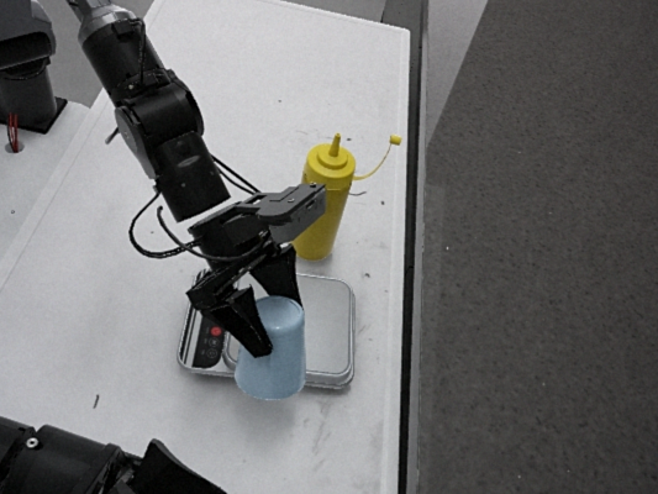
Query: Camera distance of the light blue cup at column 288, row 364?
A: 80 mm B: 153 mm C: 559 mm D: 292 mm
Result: C: 559 mm
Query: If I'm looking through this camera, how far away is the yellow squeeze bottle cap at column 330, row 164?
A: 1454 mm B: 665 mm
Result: B: 665 mm
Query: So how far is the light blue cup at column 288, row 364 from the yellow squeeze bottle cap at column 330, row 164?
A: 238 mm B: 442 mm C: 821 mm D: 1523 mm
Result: A: 238 mm
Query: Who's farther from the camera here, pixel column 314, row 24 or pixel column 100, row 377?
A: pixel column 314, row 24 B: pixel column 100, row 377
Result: A: pixel column 314, row 24
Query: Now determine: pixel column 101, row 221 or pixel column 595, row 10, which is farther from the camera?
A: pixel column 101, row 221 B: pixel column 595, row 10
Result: B: pixel column 595, row 10
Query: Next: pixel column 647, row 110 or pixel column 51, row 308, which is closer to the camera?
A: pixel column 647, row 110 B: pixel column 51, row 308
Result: B: pixel column 51, row 308
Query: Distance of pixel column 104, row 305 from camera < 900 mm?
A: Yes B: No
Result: A: Yes
